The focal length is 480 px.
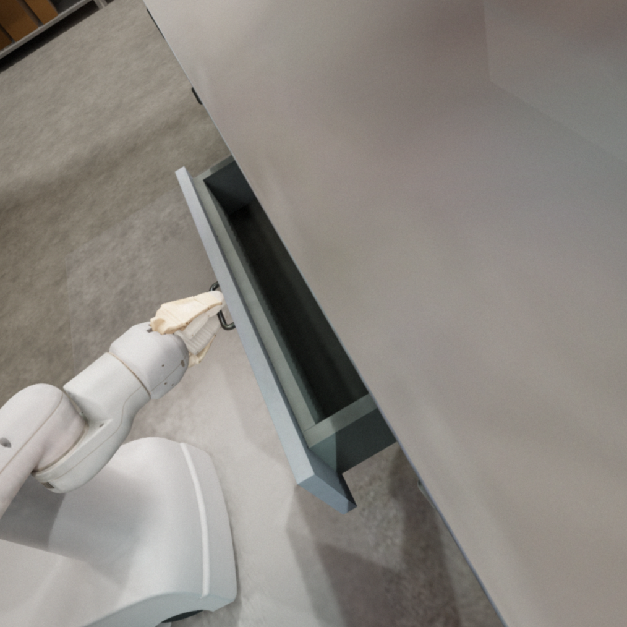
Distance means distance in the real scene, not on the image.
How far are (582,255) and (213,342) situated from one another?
1.37 meters

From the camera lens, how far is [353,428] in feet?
1.59

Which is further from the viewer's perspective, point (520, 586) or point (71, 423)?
point (71, 423)

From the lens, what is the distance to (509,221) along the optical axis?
1.168 ft

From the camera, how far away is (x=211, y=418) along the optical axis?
1428mm

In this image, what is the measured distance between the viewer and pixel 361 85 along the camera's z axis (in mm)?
521

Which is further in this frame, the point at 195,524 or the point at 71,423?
the point at 195,524

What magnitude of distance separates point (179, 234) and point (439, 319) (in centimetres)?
179.8

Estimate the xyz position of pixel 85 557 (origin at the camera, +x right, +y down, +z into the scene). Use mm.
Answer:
(-431, 460, 912)

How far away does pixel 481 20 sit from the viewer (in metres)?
0.51

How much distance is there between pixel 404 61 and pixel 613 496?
1.496 feet

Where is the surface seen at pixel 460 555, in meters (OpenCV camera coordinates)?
(0.308, 0.506, 1.012)

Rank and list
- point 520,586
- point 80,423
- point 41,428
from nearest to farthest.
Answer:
point 520,586 < point 41,428 < point 80,423

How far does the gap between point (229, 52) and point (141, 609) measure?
1.01 meters

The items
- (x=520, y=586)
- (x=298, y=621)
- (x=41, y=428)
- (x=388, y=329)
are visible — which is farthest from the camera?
(x=298, y=621)

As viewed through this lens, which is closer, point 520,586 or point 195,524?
point 520,586

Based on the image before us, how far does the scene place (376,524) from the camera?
1.10 meters

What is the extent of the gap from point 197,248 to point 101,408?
1.40 meters

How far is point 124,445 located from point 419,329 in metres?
1.00

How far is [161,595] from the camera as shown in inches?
36.76

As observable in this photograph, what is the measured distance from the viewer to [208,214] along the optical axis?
746mm

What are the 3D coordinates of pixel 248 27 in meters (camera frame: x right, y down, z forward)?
(-0.096, -0.418, 0.709)

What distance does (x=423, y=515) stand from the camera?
1.08 m
